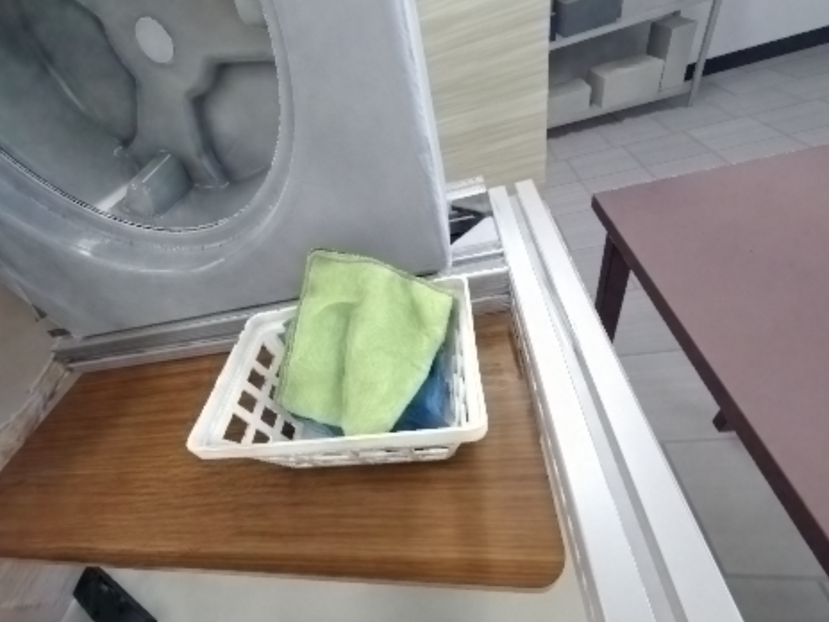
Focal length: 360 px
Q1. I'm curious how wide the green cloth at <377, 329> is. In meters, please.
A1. 0.084 meters

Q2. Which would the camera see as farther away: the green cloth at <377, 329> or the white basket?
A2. the white basket

